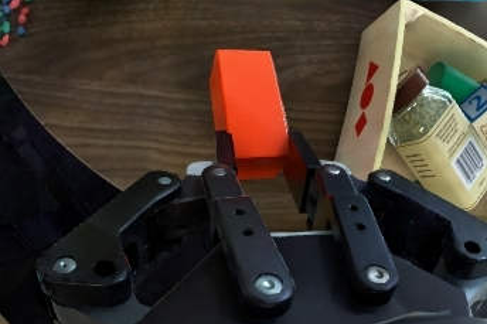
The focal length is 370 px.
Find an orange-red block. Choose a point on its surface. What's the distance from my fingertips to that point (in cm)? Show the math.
Where the fingertips would meet: pixel (256, 149), depth ≈ 17.3 cm
Orange-red block: pixel (234, 85), depth ≈ 17.7 cm
Ahead = object depth − fingertip depth = 17.7 − 17.3 = 0.4 cm
Right of the fingertips ≈ -1.0 cm
Down from the fingertips ≈ -3.0 cm
Total distance = √(ahead² + right² + down²) = √(0.4² + (-1.0)² + (-3.0)²) = 3.2 cm
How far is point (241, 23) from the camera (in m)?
0.263
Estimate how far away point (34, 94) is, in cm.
25.2
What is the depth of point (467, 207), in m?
0.194
